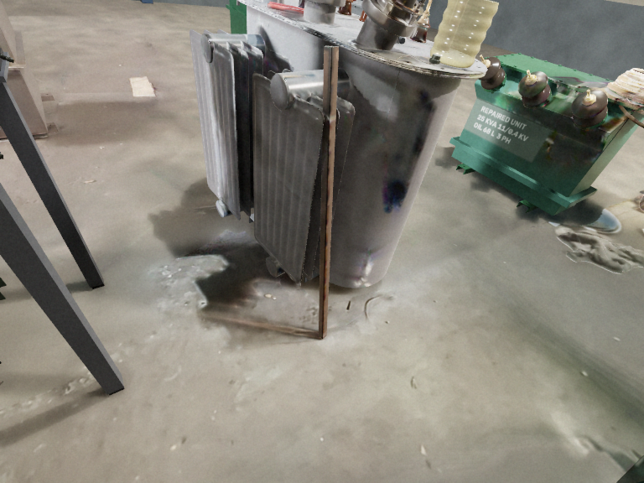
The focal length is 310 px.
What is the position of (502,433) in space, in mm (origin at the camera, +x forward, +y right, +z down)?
(1020, 586, 624)

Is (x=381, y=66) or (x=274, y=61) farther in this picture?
(x=274, y=61)

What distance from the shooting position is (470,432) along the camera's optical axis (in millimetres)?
1011

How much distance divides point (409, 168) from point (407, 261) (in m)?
0.698

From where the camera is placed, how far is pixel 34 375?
3.180 feet

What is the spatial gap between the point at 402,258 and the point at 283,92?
106.1cm

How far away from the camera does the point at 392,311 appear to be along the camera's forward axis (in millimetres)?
1331

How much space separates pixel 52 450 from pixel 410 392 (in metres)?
1.053

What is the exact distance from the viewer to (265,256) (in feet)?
4.841

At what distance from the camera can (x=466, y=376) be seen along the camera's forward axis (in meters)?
1.155

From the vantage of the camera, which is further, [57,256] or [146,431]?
[57,256]

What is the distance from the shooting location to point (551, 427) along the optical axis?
105.6 cm

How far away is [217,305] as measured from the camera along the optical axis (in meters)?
1.240

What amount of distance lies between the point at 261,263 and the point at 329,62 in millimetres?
952

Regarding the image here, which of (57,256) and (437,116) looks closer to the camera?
(437,116)

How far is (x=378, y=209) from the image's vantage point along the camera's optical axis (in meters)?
1.063

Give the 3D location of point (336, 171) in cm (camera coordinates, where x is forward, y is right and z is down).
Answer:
(90.2, 4.2, -20.1)
